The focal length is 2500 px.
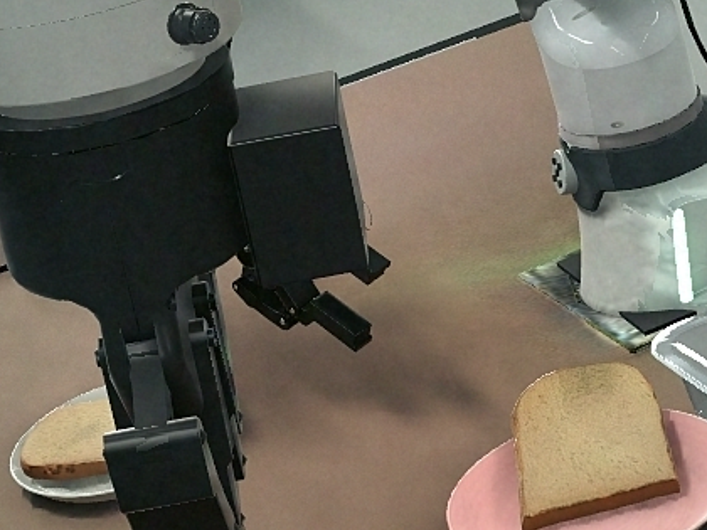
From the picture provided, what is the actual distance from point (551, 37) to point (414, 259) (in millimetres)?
325

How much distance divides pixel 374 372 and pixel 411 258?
0.20m

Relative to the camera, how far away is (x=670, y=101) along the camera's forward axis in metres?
1.90

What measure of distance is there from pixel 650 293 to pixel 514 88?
22.22 inches

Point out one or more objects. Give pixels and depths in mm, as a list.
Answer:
- pink dish (490, 480): 1755 mm
- bread slice (564, 438): 1744 mm

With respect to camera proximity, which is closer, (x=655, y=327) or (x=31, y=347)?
(x=655, y=327)

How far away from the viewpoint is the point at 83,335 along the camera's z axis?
2197 mm

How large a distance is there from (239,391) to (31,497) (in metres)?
0.19

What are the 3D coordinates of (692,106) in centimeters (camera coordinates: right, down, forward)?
(26.1, -12.2, 191.9)

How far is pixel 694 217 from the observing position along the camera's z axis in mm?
1926

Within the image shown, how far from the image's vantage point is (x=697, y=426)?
1.74m

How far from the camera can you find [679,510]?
5.523 feet

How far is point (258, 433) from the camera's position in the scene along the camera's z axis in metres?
1.95

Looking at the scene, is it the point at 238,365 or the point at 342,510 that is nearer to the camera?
the point at 342,510

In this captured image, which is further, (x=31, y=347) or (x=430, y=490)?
(x=31, y=347)

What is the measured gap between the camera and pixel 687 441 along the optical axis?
173.8 cm

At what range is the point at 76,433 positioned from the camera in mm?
1965

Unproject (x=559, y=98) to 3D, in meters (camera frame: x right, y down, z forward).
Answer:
(0.159, -0.129, 1.925)
